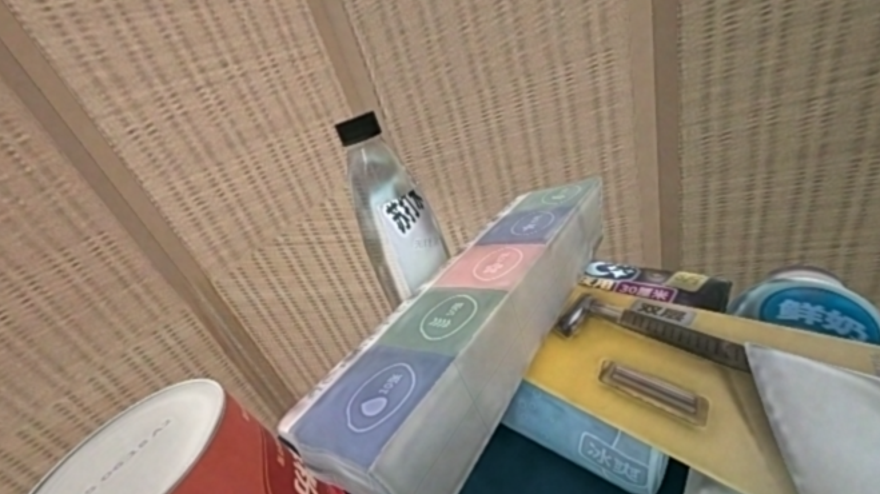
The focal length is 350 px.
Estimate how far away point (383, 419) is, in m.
0.139
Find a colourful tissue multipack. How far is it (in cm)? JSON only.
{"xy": [472, 319], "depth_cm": 17.5}
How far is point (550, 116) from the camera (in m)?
0.828
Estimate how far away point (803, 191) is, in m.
0.777
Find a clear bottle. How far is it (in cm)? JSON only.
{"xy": [411, 257], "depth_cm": 26.4}
